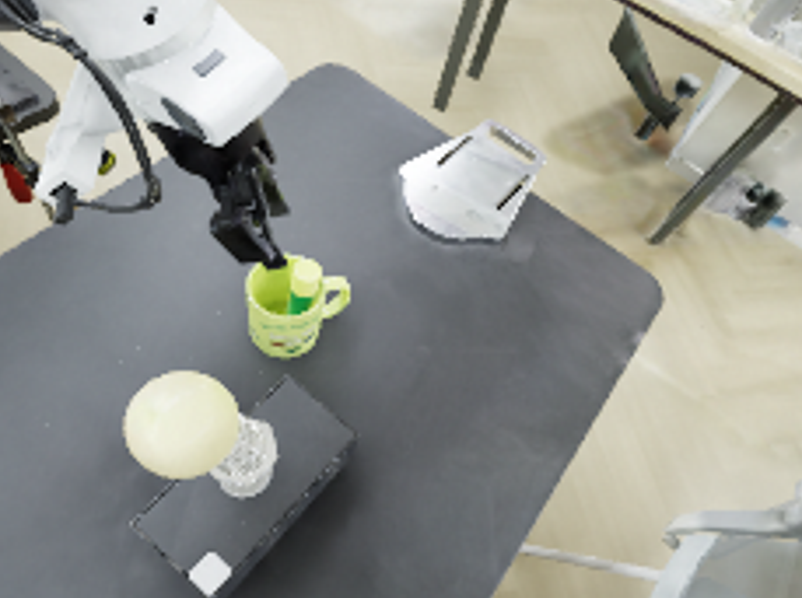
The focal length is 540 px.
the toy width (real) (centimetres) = 7
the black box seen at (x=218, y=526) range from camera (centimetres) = 49
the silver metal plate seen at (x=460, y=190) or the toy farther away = silver metal plate
